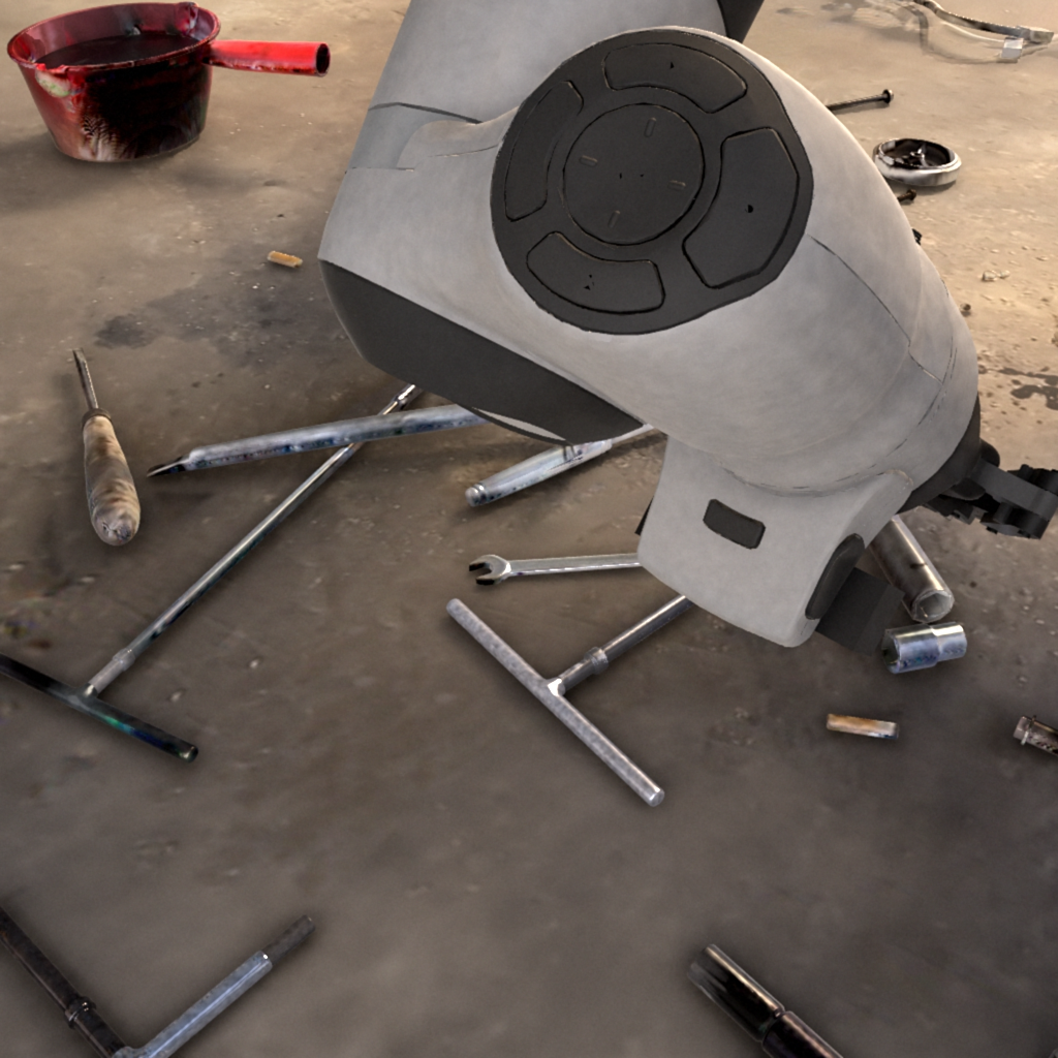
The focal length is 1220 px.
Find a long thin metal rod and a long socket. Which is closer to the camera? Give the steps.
Long thin metal rod: at (142, 732), depth ≈ 55.9 cm
Long socket: at (773, 1029), depth ≈ 43.7 cm
Comparison: 43.7 < 55.9
Answer: long socket
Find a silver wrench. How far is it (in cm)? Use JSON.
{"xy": [499, 574], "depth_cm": 64.2}
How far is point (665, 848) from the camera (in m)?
0.516
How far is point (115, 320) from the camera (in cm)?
86.3
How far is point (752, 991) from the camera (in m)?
0.448
